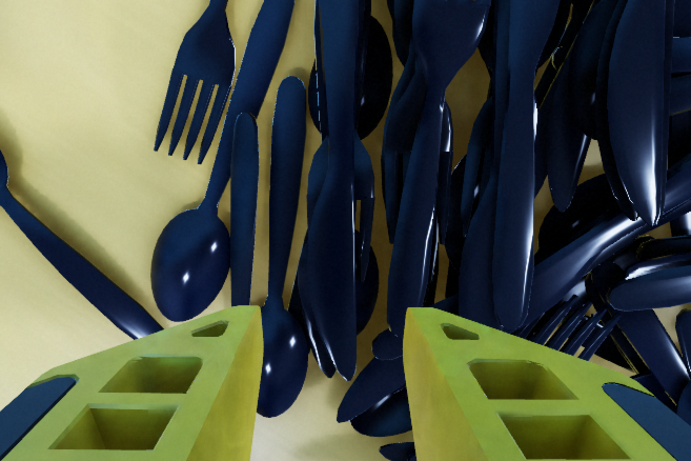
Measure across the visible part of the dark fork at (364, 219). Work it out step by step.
Actual size ≈ 4.6 cm
Endpoints: (364, 148), (364, 274)
Size in the image = 274 - 148 = 126 px
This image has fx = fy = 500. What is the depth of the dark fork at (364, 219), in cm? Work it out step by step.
Depth = focal length × actual size / size in the image = 500 × 4.6 / 126 = 18.3 cm
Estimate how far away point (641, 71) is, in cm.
15.3
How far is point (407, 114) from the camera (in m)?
0.168
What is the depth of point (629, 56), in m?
0.153
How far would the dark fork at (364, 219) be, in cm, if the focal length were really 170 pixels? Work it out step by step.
Depth = focal length × actual size / size in the image = 170 × 4.6 / 126 = 6.2 cm
